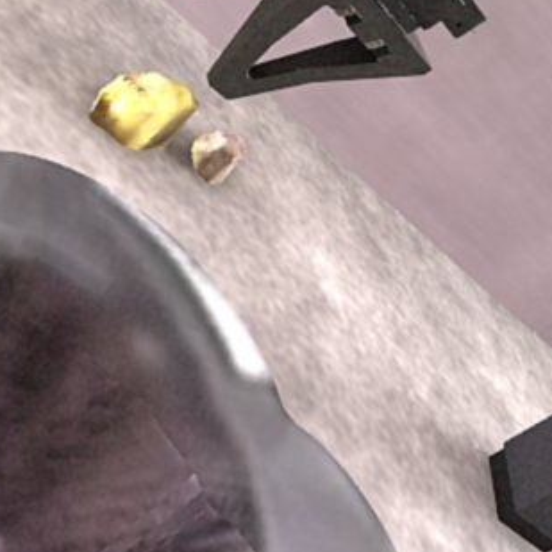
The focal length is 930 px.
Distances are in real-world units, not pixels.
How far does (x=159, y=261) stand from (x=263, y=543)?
5.8 centimetres

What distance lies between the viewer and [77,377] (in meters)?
0.173

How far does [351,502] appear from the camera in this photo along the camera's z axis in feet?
0.643

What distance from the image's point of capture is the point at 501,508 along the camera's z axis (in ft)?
1.460

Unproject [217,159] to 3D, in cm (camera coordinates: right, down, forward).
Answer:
(-2.6, -5.1, 40.9)

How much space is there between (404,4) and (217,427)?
189mm

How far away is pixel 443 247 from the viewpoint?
0.578 meters

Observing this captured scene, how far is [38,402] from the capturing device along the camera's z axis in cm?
17.3

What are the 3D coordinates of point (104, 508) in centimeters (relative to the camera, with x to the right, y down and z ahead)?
(-3.2, 4.3, 17.9)

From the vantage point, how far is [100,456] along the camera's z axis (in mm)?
179

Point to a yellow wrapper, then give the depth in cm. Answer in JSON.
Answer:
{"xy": [158, 104], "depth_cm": 37.3}

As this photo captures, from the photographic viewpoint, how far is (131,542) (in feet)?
0.589

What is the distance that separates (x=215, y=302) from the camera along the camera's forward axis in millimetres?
192

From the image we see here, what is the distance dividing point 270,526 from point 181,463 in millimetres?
22
